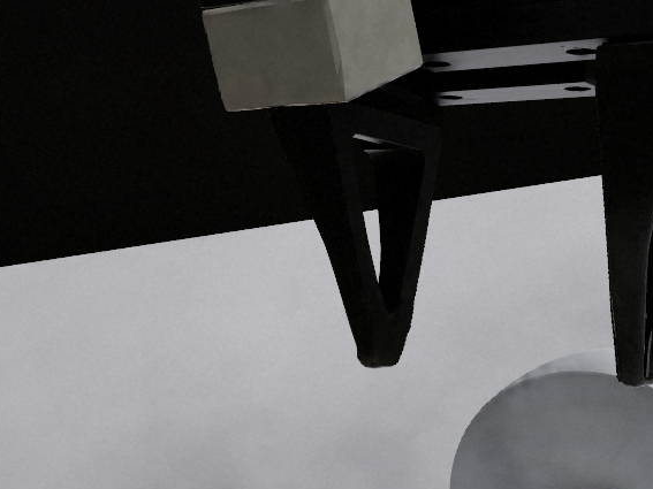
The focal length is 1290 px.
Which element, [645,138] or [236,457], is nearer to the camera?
[645,138]

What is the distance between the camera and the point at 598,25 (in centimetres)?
27.1

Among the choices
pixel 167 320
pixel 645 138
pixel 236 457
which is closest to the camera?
pixel 645 138

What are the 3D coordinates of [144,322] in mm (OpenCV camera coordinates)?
(-82, 35, 576)

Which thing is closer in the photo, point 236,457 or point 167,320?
point 236,457

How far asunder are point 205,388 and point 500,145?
1.206m

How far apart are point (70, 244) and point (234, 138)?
23.5 cm

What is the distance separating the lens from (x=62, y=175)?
1486 millimetres

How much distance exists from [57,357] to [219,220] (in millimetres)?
1024

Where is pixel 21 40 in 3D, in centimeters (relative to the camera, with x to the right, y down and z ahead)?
(-33.5, -22.4, 139.2)

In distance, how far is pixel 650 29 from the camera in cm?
26.5

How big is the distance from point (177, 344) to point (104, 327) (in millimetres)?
40

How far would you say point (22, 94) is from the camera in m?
1.423

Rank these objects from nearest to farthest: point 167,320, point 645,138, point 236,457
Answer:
1. point 645,138
2. point 236,457
3. point 167,320

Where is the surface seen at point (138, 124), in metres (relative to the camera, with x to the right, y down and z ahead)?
(-0.218, -0.139, 1.484)

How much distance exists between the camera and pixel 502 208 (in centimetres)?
68.0

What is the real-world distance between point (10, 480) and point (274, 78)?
276mm

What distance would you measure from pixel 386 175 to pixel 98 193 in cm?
119.1

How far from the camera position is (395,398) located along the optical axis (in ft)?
1.654

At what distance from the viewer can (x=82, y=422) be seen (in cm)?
49.8

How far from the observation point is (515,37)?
0.924 feet

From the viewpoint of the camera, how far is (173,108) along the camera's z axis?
148.2 centimetres
